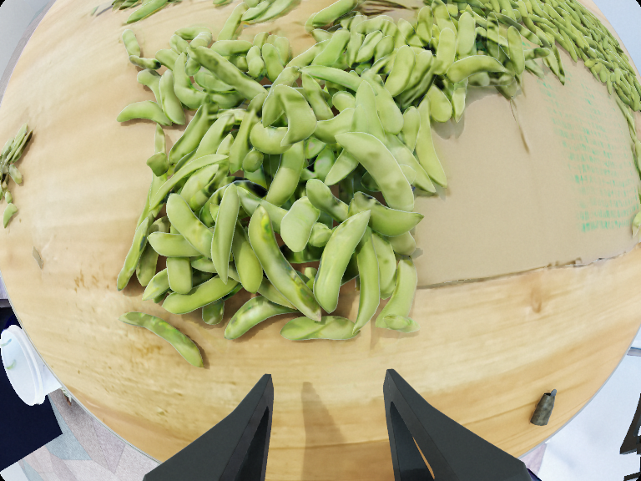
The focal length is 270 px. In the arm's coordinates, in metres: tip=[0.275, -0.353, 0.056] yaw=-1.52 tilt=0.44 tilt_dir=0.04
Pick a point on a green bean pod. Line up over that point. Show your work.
Green bean pod: at (322, 327)
Where the gripper would land: (326, 353)
Error right in the image ≈ -0.002 m
Error up in the image ≈ 0.018 m
Image right, in the arm's axes = (cos(yaw), sin(yaw)) = (cos(-1.52), sin(-1.52)) = (0.051, -0.999)
Image up, in the arm's axes = (-sin(yaw), cos(yaw)) = (0.999, 0.051)
Move = error right × image right + error up × image up = -0.002 × (0.051, -0.999) + 0.018 × (0.999, 0.051) = (0.018, 0.003) m
Target = tip + move = (0.275, -0.353) + (0.018, 0.003) = (0.293, -0.350) m
Distance to move = √(0.018² + 0.003²) = 0.018 m
Lined up before moving (within 0.02 m)? 0.018 < 0.02, so yes
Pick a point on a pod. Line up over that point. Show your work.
Pod: at (368, 283)
Where the gripper would land: (326, 353)
Error right in the image ≈ 0.019 m
Error up in the image ≈ 0.045 m
Image right, in the arm's axes = (cos(yaw), sin(yaw)) = (cos(-1.52), sin(-1.52)) = (0.051, -0.999)
Image up, in the arm's axes = (-sin(yaw), cos(yaw)) = (0.999, 0.051)
Move = error right × image right + error up × image up = 0.019 × (0.051, -0.999) + 0.045 × (0.999, 0.051) = (0.046, -0.017) m
Target = tip + move = (0.275, -0.353) + (0.046, -0.017) = (0.321, -0.370) m
Distance to move = √(0.046² + (-0.017)²) = 0.049 m
Lined up before moving (within 0.02 m)? 0.049 ≥ 0.02, so no
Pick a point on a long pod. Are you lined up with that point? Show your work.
Long pod: at (311, 309)
Where the gripper would land: (326, 353)
Error right in the image ≈ -0.007 m
Error up in the image ≈ 0.031 m
Image right, in the arm's axes = (cos(yaw), sin(yaw)) = (cos(-1.52), sin(-1.52)) = (0.051, -0.999)
Image up, in the arm's axes = (-sin(yaw), cos(yaw)) = (0.999, 0.051)
Move = error right × image right + error up × image up = -0.007 × (0.051, -0.999) + 0.031 × (0.999, 0.051) = (0.031, 0.009) m
Target = tip + move = (0.275, -0.353) + (0.031, 0.009) = (0.306, -0.344) m
Distance to move = √(0.031² + 0.009²) = 0.032 m
Lined up (within 0.02 m)? 0.032 ≥ 0.02, so no
